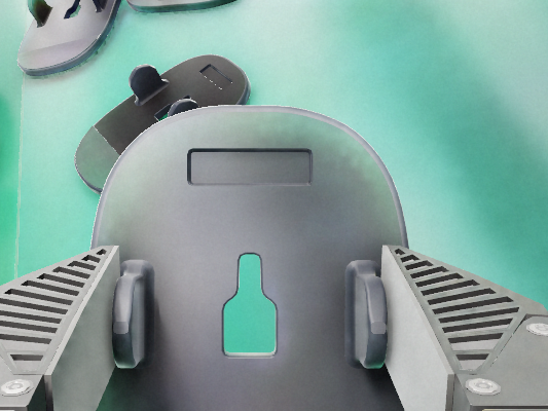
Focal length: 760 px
Depth to point (x=286, y=301), please. Measure in cm. No need to be exact. Number only. Answer: 20
Depth to point (x=246, y=343), please. Measure in cm. No need to be exact. Number only. Answer: 38
Depth to point (x=440, y=351), please. Measure in cm. No need to be exact. Number only. Answer: 13
Depth to point (x=393, y=364), please. Measure in cm. No need to be exact. Number only. Answer: 17
Depth to point (x=434, y=261), please. Measure in cm. No need to be exact. Number only. Answer: 18
